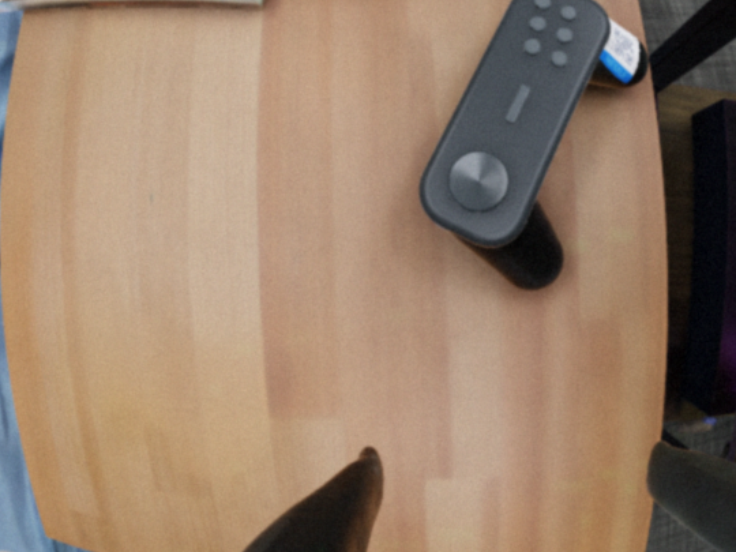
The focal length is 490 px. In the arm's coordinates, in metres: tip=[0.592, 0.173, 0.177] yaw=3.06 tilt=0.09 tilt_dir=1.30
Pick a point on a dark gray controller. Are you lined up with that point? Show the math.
Dark gray controller: pixel (537, 68)
Going straight down, the gripper lands at: (483, 376)
Error right in the picture ≈ 0.015 m
Error up in the picture ≈ 0.156 m
Picture right, in the arm's axes = (cos(yaw), sin(yaw)) = (cos(3.06), sin(3.06)) = (-0.997, 0.082)
Picture up, in the arm's axes = (-sin(yaw), cos(yaw)) = (-0.082, -0.997)
Move = error right × picture right + error up × picture up = 0.015 × (-0.997, 0.082) + 0.156 × (-0.082, -0.997) = (-0.028, -0.154) m
New position = tip + move = (0.592, 0.173) + (-0.028, -0.154) = (0.564, 0.019) m
Distance to move = √((-0.028)² + (-0.154)²) = 0.157 m
Lined up (within 0.02 m)? 0.157 ≥ 0.02, so no
